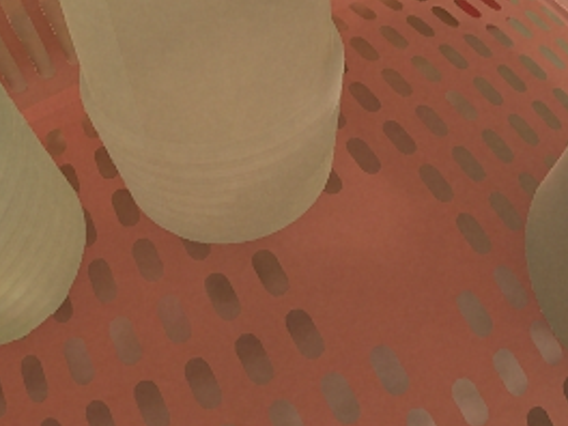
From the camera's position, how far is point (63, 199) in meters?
0.125

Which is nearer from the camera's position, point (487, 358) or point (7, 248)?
point (7, 248)

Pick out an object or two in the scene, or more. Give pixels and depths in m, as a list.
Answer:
- pink basket rack [379,237]: 0.139 m

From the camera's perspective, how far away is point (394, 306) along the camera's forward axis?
12.9 cm

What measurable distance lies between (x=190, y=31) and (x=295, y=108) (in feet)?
0.110

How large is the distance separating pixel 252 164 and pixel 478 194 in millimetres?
81

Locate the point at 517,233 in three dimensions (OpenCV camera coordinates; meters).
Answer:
(0.074, 0.007, 0.139)

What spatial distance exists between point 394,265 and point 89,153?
10.7 cm

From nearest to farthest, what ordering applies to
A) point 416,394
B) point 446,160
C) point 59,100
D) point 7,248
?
point 7,248, point 416,394, point 446,160, point 59,100

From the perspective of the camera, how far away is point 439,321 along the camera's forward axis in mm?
127

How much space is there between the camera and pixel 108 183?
0.147 metres

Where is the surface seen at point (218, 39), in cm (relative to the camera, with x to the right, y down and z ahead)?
(-1.1, -3.0, 7.7)

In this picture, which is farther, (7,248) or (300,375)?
(300,375)

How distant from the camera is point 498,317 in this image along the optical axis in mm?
127

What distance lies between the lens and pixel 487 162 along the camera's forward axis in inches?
5.94

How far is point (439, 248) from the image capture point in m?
0.137

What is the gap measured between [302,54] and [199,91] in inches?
0.88

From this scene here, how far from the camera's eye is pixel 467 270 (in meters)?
0.134
